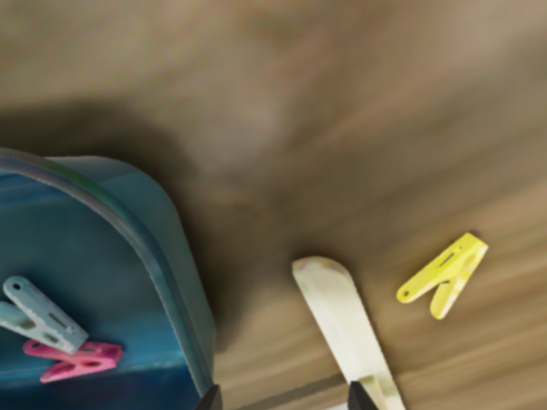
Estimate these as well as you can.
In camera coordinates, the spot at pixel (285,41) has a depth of 13 centimeters.
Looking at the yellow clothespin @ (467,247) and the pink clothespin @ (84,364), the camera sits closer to the yellow clothespin.
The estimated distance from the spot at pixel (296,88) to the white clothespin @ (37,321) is 20 centimeters.
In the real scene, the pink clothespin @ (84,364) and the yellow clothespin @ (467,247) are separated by 24 centimeters, point to point.
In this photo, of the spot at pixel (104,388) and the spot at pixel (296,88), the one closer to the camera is the spot at pixel (296,88).
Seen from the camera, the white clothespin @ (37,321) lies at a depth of 17 centimeters.
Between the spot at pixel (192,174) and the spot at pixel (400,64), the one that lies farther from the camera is the spot at pixel (192,174).
